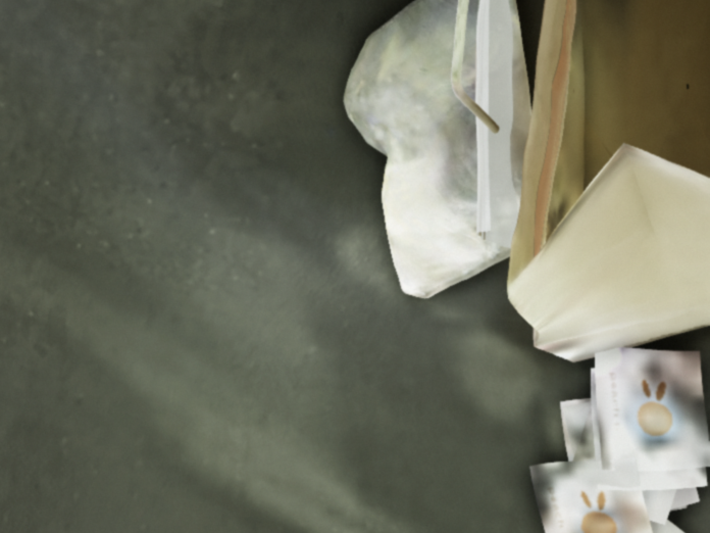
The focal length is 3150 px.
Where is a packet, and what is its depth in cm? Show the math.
Pixel: (657, 398)
Endpoints: (647, 349), (656, 470)
Span in pixels = √((656 - 647)² + (470 - 349)²) = 121 px
True span ≈ 5.8 cm
Depth = focal length × true span / span in pixels = 3150 × 5.8 / 121 = 151.0 cm
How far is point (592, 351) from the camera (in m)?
1.50
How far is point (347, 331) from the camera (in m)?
1.52
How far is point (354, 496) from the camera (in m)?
1.52
